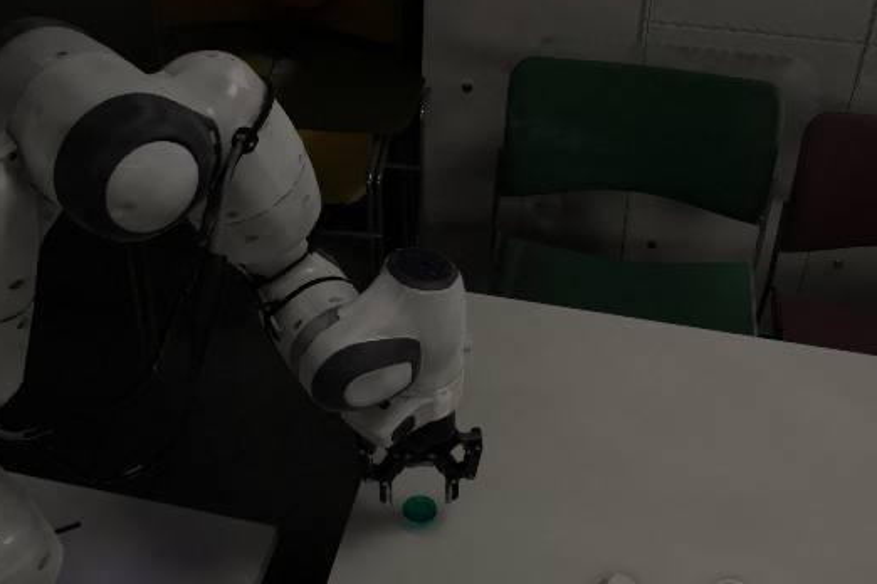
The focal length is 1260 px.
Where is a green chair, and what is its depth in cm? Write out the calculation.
Pixel: (567, 133)
Edges: (495, 174), (769, 209)
Size in pixels = √((769 − 495)² + (209 − 174)²) = 276 px
Real size ≈ 48.3 cm
Distance from the camera = focal length × real size ÷ size in pixels = 1260 × 48.3 ÷ 276 = 220.5 cm
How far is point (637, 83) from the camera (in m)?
2.127
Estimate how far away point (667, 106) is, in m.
2.139
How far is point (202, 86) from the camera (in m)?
0.923
